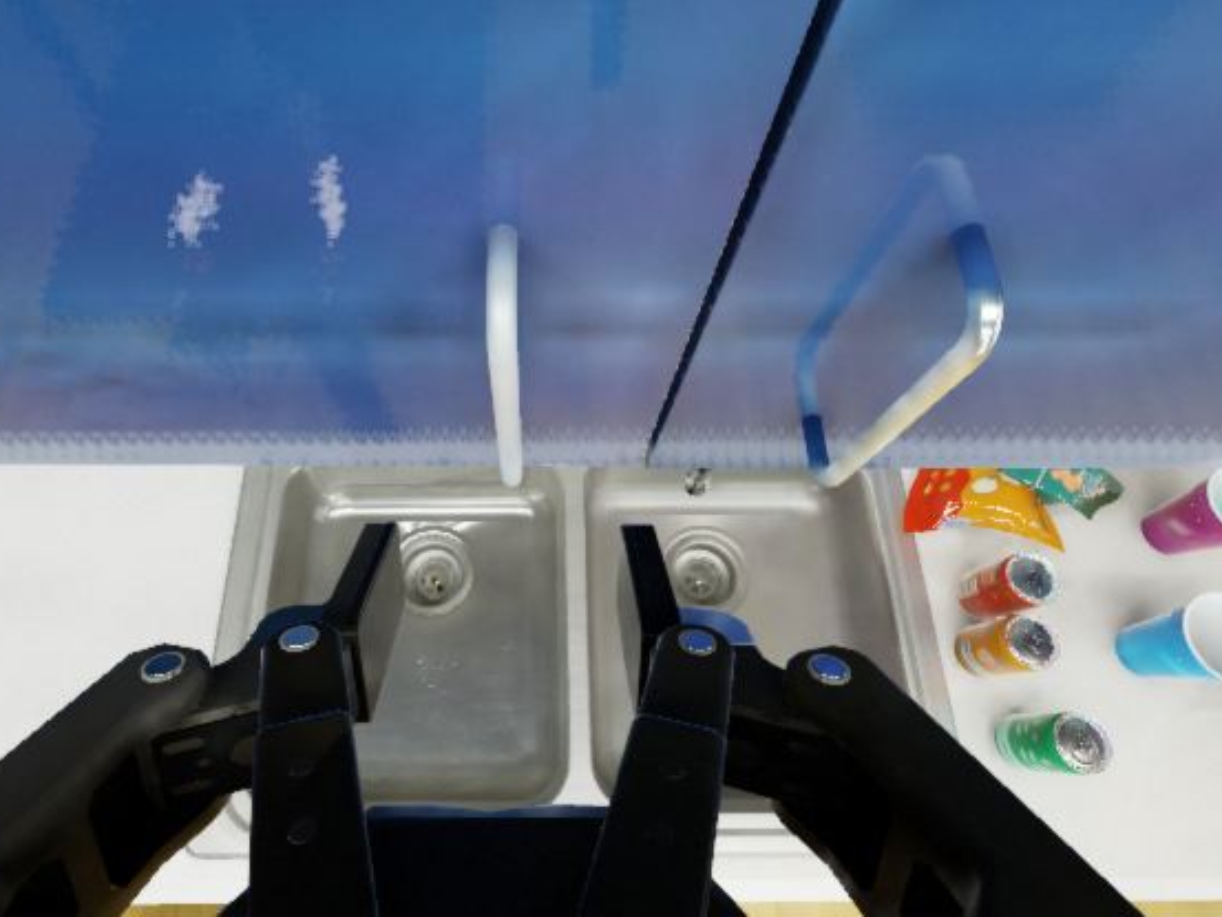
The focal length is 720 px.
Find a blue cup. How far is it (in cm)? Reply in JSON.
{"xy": [1220, 646], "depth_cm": 76.6}
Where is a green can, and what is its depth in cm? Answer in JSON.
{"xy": [1083, 736], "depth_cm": 69.6}
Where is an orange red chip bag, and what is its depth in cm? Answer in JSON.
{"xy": [933, 489], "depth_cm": 89.5}
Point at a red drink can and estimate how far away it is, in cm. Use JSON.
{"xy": [1002, 577], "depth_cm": 76.5}
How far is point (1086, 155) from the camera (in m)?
0.14
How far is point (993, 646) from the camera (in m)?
0.75
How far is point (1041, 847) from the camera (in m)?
0.08
